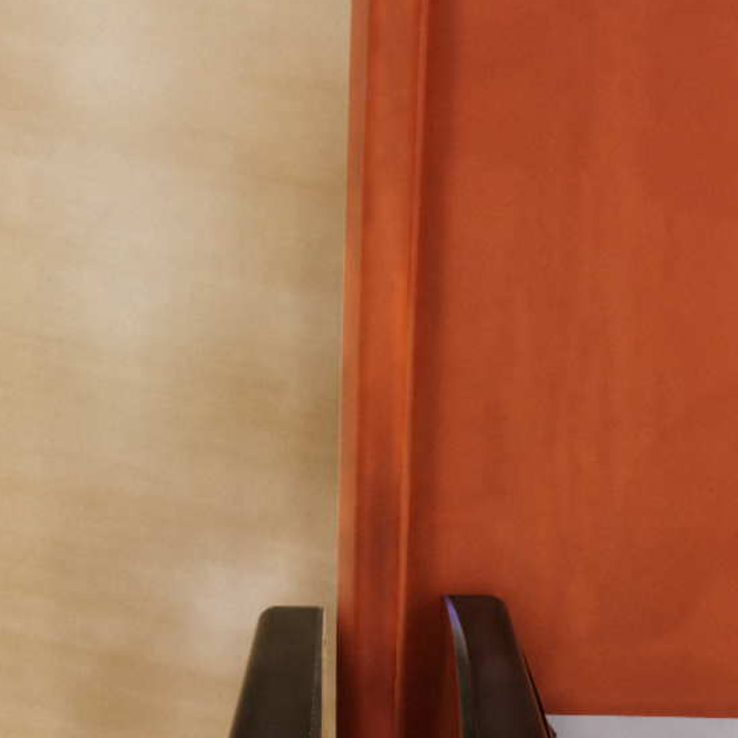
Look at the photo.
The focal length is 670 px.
Question: Distance of the point at 94,637 from the lens, in cm? Round it. Just the number.
Answer: 17

Question: If you measured straight from the point at 94,637 to the point at 573,517 with a ruler, what would you get, in cm? Round it. Just the number.
Answer: 15

Question: What is the true 3D distance from the point at 38,498 to the point at 8,43, in cm? Round it. Just the number.
Answer: 11

Question: Estimate the real-world distance between the point at 501,256 and the point at 505,163. (Unit: cm) Round it. Just the number.
Answer: 1

Question: Which is nearest the camera out of the point at 38,498 and the point at 501,256?
Answer: point at 501,256

Question: What's the camera depth reading for the point at 505,163, in cm? Round it. Just the number.
Answer: 7

